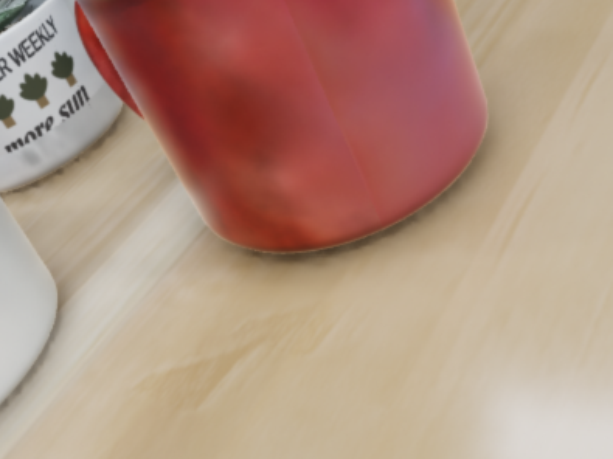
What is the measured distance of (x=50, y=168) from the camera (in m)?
0.276

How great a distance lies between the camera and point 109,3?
0.482 ft

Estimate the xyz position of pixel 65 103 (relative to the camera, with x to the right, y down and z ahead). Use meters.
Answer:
(-0.089, -0.047, 0.270)

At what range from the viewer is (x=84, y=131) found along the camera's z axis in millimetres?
279

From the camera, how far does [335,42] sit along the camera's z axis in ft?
0.484

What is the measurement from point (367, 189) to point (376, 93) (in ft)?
0.072

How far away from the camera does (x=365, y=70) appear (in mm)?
153

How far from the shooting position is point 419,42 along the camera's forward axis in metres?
0.159

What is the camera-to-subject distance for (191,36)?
0.144 metres

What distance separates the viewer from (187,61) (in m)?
0.149

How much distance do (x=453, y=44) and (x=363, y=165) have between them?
3.5cm

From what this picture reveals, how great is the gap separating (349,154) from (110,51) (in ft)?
0.191

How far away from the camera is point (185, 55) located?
148mm

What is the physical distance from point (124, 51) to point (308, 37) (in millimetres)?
41

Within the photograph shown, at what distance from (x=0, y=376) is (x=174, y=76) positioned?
8.5cm

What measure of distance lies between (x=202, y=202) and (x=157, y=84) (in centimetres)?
3.7

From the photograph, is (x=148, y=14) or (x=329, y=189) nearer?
(x=148, y=14)

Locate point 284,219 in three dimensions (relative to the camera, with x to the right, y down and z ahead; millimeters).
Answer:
(-5, -2, 172)

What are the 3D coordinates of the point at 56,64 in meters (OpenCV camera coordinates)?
(-0.091, -0.061, 0.264)
